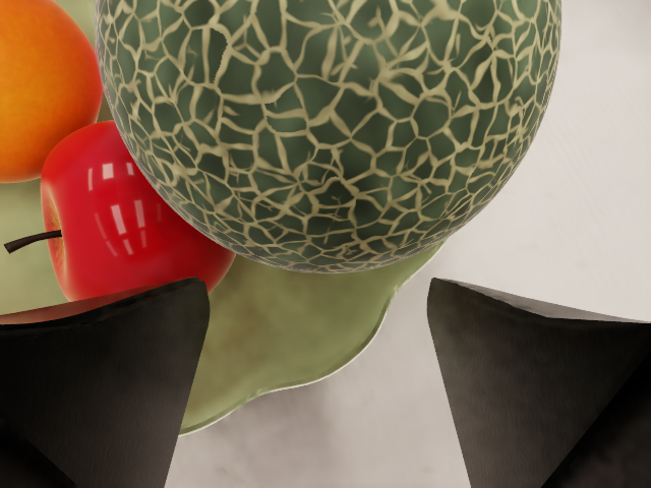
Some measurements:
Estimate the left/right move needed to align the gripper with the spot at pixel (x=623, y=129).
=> 0.163 m to the right.
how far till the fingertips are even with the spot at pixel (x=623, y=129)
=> About 0.141 m.
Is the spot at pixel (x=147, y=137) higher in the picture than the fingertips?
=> Yes.
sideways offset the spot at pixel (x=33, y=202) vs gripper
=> 0.132 m to the left.
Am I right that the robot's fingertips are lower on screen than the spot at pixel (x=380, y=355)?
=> No.
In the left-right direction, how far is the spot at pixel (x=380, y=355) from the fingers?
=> 0.027 m to the right.
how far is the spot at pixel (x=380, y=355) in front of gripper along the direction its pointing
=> About 0.034 m.
